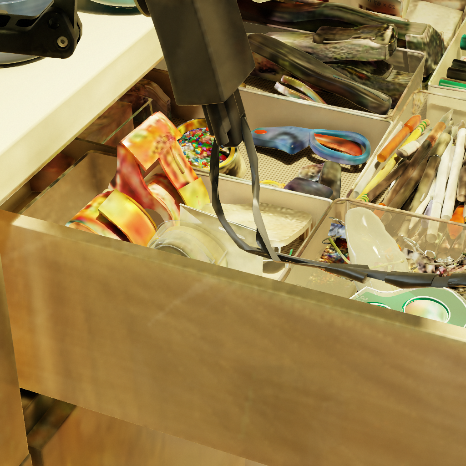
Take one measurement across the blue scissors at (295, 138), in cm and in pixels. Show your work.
True size ≈ 11.9 cm
Endpoints: (252, 130), (370, 152)
Size in the image = √((370 − 252)² + (152 − 130)²) = 120 px
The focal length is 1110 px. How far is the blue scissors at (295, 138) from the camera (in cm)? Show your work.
Depth = focal length × true size ÷ size in the image = 1110 × 11.9 ÷ 120 = 110.1 cm
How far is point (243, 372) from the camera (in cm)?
73.0
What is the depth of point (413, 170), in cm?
99.3
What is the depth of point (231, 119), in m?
0.47
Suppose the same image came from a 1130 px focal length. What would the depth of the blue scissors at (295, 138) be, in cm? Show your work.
Depth = focal length × true size ÷ size in the image = 1130 × 11.9 ÷ 120 = 112.1 cm
